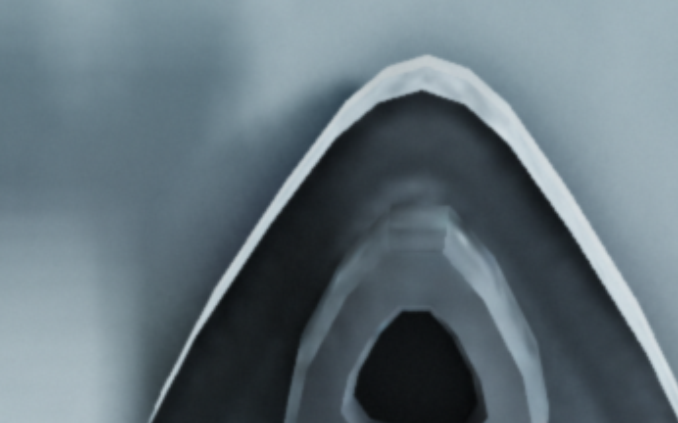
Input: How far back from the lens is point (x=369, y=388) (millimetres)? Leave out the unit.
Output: 72
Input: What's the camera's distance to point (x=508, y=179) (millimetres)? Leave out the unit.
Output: 70
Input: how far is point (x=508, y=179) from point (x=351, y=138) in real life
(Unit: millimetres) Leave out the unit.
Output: 7
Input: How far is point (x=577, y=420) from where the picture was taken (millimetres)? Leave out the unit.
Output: 73
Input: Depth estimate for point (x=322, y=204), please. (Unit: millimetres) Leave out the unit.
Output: 71
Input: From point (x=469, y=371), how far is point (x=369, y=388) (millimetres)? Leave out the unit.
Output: 4
